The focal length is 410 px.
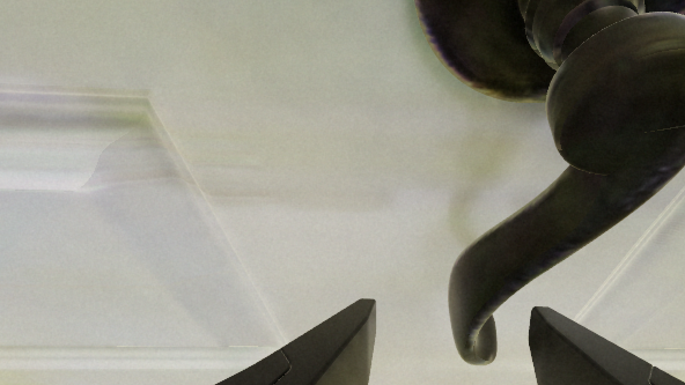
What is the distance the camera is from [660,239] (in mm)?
170

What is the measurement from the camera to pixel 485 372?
30.4cm

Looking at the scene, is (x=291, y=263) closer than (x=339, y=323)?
No

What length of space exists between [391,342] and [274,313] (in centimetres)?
7.9

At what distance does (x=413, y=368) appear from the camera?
304 mm

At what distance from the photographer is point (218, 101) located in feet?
0.422

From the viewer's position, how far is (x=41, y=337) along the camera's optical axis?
0.962 feet

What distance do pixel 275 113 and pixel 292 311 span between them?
141mm

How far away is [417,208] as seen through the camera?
0.156m

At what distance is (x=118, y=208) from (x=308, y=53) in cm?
11.3

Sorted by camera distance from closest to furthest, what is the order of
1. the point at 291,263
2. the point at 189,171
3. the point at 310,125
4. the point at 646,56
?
the point at 646,56 < the point at 310,125 < the point at 189,171 < the point at 291,263

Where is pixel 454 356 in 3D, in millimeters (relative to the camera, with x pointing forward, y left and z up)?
(279, -81, -117)

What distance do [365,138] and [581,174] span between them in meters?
0.073

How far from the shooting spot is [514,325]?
231 mm

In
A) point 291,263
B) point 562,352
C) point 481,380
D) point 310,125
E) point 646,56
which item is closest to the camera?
point 646,56

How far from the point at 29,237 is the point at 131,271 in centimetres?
3.9

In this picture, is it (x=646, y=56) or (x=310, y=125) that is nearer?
(x=646, y=56)

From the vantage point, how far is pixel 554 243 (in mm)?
77

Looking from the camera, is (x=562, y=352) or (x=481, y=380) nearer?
(x=562, y=352)

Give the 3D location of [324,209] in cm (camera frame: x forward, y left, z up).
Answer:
(16.3, 0.5, -0.7)

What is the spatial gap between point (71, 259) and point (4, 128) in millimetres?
72

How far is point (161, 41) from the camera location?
11.7 centimetres

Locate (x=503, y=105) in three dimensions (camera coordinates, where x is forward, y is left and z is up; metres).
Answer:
(0.114, -0.048, 0.025)
